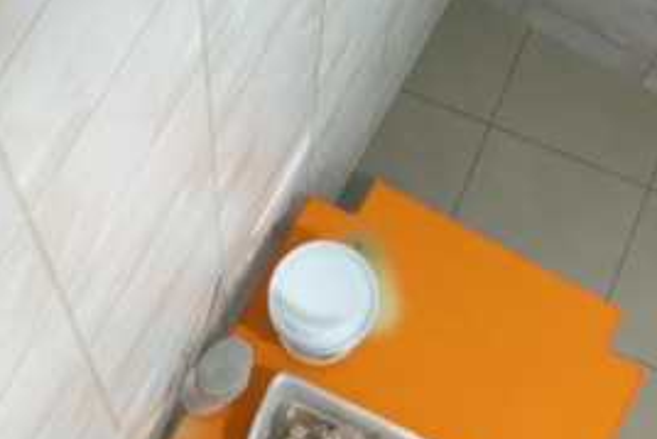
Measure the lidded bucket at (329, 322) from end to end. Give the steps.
True span ≈ 19.4 cm
Opposite edges: (297, 247), (349, 350)
Span in pixels = √((349 − 297)² + (350 − 247)²) = 115 px
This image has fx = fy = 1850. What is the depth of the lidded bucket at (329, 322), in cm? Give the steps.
Depth = focal length × true span ÷ span in pixels = 1850 × 19.4 ÷ 115 = 312.1 cm
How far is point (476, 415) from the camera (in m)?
3.203
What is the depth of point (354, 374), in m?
3.204
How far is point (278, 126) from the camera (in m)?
2.786
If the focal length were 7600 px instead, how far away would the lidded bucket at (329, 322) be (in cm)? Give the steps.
Depth = focal length × true span ÷ span in pixels = 7600 × 19.4 ÷ 115 = 1282.1 cm
